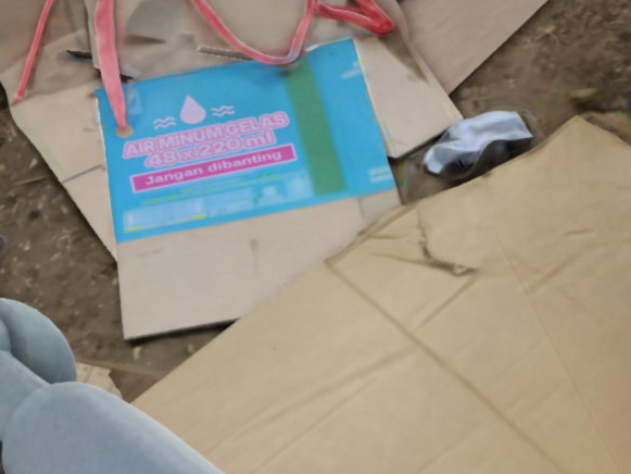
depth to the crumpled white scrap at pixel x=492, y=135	5.1 ft.
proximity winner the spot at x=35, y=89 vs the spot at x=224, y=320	The spot at x=224, y=320.
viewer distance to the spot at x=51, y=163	5.3 ft.
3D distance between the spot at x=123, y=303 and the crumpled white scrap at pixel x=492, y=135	1.4 ft.
